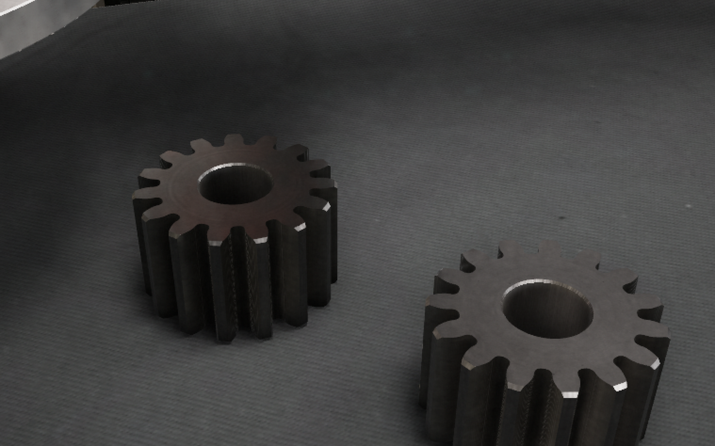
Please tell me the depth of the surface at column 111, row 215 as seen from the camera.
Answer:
It's about 9.2 inches away.
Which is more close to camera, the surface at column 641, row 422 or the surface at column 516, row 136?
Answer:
It's the surface at column 641, row 422.
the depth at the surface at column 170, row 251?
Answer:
About 7.6 inches.
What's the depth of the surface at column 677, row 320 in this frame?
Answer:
About 8.0 inches from the camera.
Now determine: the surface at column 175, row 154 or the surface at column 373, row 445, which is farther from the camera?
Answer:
Farther: the surface at column 175, row 154
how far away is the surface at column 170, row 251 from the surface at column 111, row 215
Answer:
Estimated: 1.8 inches.
